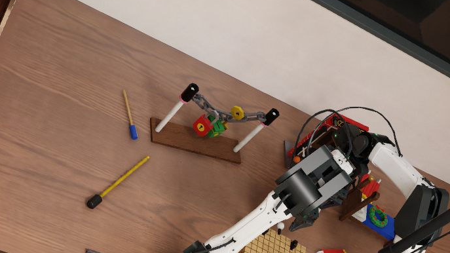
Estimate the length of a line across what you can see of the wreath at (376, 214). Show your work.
Real size ~ 6.7 cm
Opposite edges: (373, 205), (382, 226)
Size in the image = sqrt((382 - 373)**2 + (226 - 205)**2) = 23 px
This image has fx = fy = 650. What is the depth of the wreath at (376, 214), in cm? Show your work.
Depth = focal length * real size / size in the image = 650 * 6.7 / 23 = 189.3 cm
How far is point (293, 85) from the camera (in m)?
2.015
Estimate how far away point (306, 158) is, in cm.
128.5
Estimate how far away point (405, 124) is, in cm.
210.6
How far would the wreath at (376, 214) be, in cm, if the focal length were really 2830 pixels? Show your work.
Depth = focal length * real size / size in the image = 2830 * 6.7 / 23 = 824.4 cm
